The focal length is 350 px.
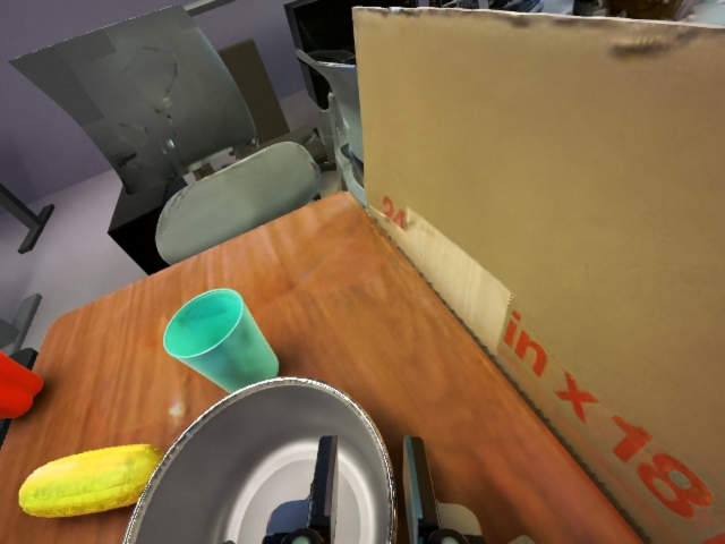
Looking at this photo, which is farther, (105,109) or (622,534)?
(105,109)

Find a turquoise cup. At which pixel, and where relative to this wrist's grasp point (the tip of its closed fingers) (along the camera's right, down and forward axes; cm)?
(232,359), offset (-7.9, -2.2, 6.5)

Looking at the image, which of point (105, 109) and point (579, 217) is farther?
point (105, 109)

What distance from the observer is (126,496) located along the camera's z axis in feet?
0.624

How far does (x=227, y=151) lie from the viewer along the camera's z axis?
1.167 metres

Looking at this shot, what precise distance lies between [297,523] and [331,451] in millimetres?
26

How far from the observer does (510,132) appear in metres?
0.178

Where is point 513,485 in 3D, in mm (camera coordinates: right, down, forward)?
(74, 104, 169)

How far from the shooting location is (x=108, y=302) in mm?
362

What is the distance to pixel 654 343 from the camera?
142 millimetres

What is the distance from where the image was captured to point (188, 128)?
1.110 m

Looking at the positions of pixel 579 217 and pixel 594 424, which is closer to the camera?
pixel 579 217

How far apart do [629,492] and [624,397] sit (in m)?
0.061

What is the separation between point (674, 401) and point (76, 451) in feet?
1.154

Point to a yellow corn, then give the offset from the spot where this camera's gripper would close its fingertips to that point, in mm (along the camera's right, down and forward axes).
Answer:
(96,478), offset (-150, 41, 53)

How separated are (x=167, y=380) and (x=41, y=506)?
3.65 inches

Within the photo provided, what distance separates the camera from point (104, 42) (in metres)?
0.950

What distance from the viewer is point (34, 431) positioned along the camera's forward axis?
0.874 feet

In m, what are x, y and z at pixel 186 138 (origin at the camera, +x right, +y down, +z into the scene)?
(-0.569, -0.430, 1.121)
